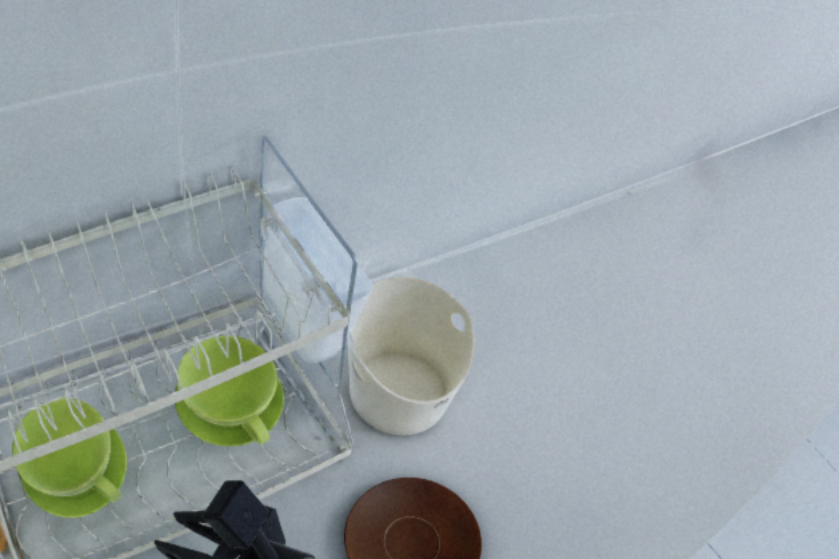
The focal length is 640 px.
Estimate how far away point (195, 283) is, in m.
0.71
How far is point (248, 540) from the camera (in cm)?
43.2
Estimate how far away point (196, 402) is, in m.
0.64
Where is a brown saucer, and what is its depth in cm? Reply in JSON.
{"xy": [408, 514], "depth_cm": 67.1}
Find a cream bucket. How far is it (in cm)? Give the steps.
Position in the image: (426, 354)
Endpoints: (372, 426), (440, 288)
Size in pixels = √((440 - 372)² + (426 - 288)²) = 154 px
True size ≈ 18.9 cm
Distance from the camera = focal length × true size / size in pixels = 640 × 18.9 / 154 = 78.5 cm
